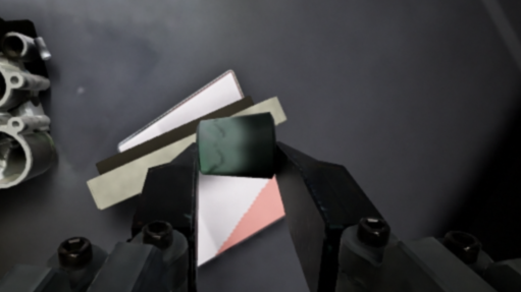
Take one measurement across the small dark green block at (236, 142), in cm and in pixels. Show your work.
Physical size ≈ 2.0 cm
Endpoints: (236, 116), (236, 177)
Size in pixels = 177 − 116 = 61 px
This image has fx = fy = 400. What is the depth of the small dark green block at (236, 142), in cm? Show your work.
Distance from the camera = focal length × physical size / size in pixels = 400 × 2.0 / 61 = 13.1 cm
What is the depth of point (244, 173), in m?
0.128
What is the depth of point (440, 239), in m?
0.069
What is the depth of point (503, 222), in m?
0.195
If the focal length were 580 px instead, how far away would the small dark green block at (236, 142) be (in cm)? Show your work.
Distance from the camera = focal length × physical size / size in pixels = 580 × 2.0 / 61 = 19.0 cm
